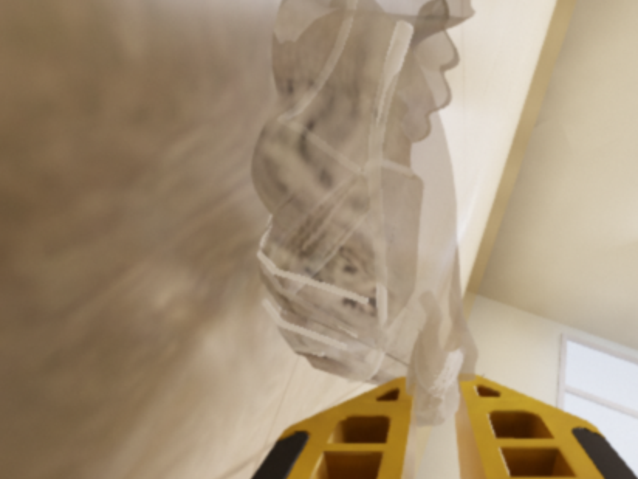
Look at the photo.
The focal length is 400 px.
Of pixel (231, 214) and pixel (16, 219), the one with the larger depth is pixel (231, 214).
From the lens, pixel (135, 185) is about 3.7 inches away.
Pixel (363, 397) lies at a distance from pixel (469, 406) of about 1.0 inches.
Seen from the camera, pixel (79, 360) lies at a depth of 3.8 inches.
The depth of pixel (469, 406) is 3.2 inches.
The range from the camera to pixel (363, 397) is 3.7 inches.
